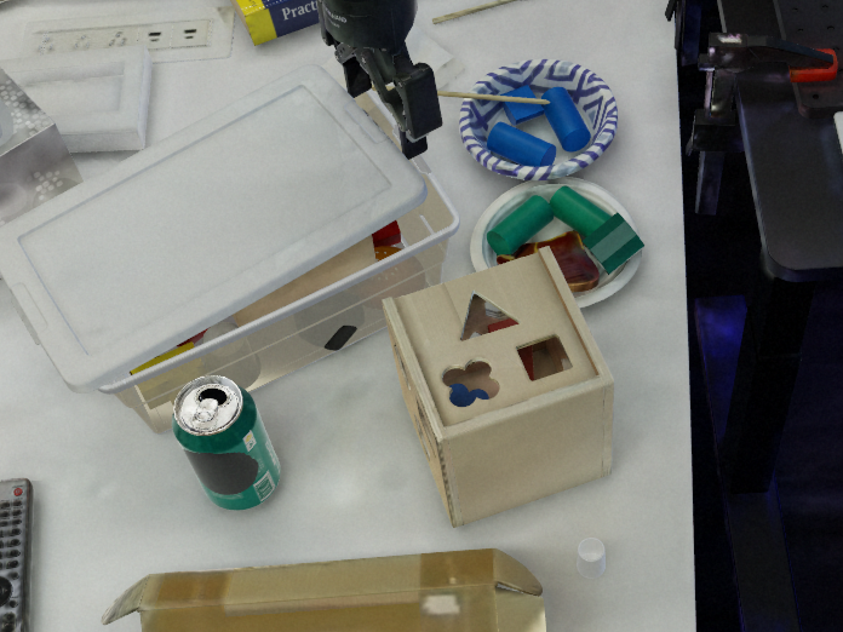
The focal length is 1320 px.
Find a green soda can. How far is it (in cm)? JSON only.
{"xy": [228, 475], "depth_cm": 103.3}
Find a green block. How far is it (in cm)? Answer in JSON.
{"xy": [613, 237], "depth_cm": 114.6}
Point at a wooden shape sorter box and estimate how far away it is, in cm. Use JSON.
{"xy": [489, 464], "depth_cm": 99.9}
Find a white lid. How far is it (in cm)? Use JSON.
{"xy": [286, 167], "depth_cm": 111.8}
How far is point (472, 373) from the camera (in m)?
1.127
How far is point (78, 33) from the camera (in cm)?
140.9
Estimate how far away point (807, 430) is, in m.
1.940
